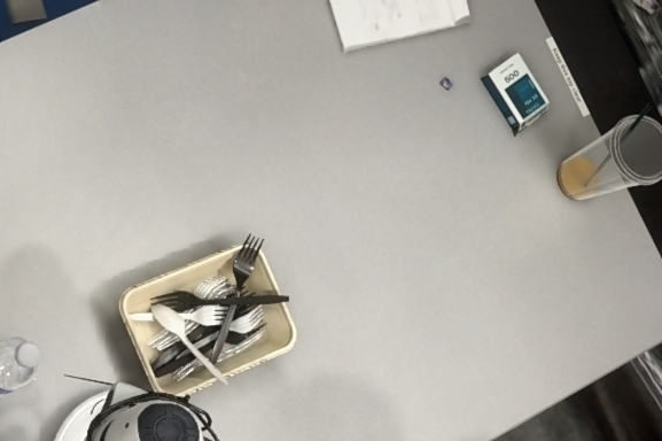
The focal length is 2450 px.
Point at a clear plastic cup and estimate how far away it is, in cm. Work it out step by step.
Pixel: (578, 180)
Endpoints: (582, 149), (602, 193)
Size in the image = sqrt((602 - 582)^2 + (193 - 149)^2) = 48 px
Actual size ≈ 6.8 cm
Distance = focal length * actual size / size in the image = 2450 * 6.8 / 48 = 347.1 cm
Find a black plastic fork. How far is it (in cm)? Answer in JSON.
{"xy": [187, 300], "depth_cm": 316.6}
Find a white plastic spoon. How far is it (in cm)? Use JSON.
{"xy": [163, 317], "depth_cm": 313.7}
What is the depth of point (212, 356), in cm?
316.0
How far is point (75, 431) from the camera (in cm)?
306.4
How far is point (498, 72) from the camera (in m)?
3.431
